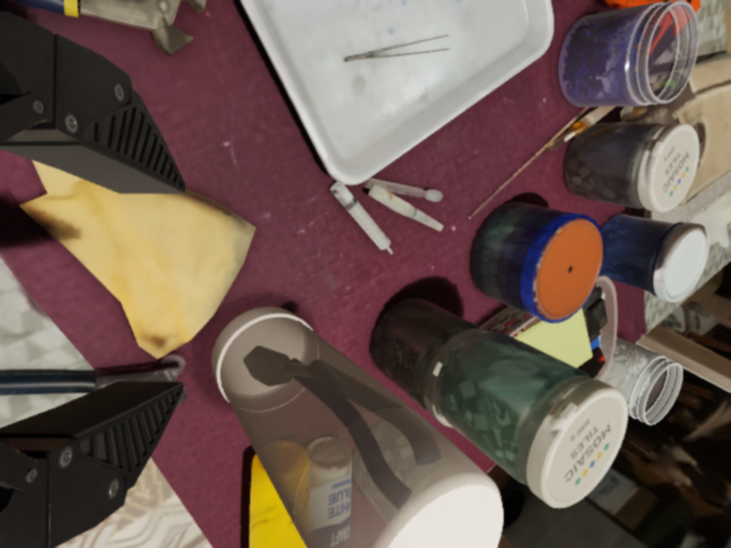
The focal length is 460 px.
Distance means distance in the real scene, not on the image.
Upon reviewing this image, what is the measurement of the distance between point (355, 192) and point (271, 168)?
0.293 feet

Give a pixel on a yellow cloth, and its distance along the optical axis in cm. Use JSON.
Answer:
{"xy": [146, 252], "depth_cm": 34.8}

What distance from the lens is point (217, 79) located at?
0.360 meters

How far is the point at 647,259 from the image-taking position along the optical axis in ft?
2.038

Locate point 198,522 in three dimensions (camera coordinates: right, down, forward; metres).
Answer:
(-0.168, 0.249, 0.464)

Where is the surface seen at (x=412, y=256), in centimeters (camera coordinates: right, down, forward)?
(5.3, -2.0, 51.3)

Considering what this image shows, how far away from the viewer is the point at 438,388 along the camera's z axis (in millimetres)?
412

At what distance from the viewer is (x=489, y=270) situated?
534mm

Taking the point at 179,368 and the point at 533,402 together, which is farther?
the point at 179,368

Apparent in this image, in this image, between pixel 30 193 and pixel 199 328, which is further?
pixel 199 328

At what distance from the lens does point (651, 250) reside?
0.616m

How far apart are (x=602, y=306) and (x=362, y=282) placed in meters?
0.358

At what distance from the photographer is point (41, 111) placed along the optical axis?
0.107 metres

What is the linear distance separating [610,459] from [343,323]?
267 mm

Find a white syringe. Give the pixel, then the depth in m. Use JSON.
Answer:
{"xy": [348, 202], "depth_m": 0.434}

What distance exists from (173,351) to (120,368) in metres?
0.042

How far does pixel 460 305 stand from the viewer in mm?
576

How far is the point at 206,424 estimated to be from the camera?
0.438m

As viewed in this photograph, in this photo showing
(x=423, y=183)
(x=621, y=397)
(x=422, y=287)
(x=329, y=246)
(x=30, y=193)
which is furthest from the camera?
(x=422, y=287)
